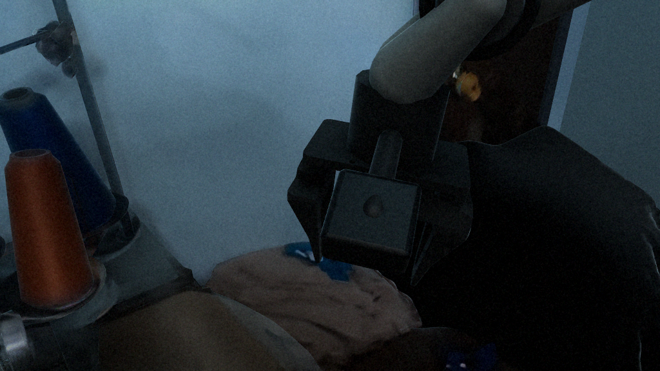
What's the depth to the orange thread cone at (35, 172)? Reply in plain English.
From the look of it, the orange thread cone at (35, 172) is 18.7 inches from the camera.
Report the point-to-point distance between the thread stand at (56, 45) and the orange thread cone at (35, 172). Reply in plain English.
The estimated distance from the orange thread cone at (35, 172) to the thread stand at (56, 45) is 8.6 inches.
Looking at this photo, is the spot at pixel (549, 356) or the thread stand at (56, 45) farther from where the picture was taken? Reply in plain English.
Ranking the spot at pixel (549, 356) and the thread stand at (56, 45) by depth, the farther comes out as the spot at pixel (549, 356).
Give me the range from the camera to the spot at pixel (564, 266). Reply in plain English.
The spot at pixel (564, 266) lies at roughly 34.5 inches from the camera.
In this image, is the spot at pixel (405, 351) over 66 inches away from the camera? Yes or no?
No.
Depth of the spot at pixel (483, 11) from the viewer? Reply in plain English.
The range from the camera to the spot at pixel (483, 11) is 8.1 inches.
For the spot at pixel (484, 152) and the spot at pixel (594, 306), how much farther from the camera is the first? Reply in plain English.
The camera's distance to the spot at pixel (484, 152) is greater than its distance to the spot at pixel (594, 306) by 14.5 inches.
